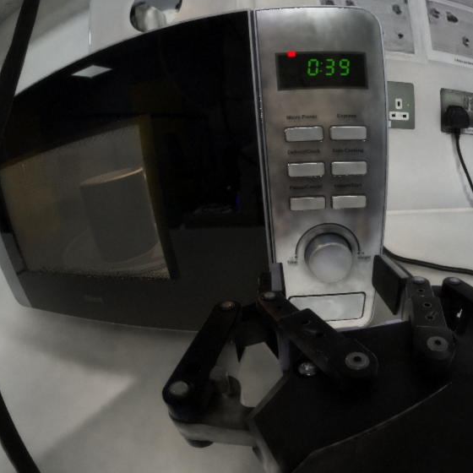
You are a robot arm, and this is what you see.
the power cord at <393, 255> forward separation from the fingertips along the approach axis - 15.1 cm
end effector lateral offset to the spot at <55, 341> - 27.3 cm left
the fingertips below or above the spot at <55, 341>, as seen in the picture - Above
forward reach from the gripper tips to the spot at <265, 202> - 1.8 cm
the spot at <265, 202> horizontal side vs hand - Left
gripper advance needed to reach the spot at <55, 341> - 2.3 cm
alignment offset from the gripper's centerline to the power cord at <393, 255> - 12.6 cm right / 5.1 cm down
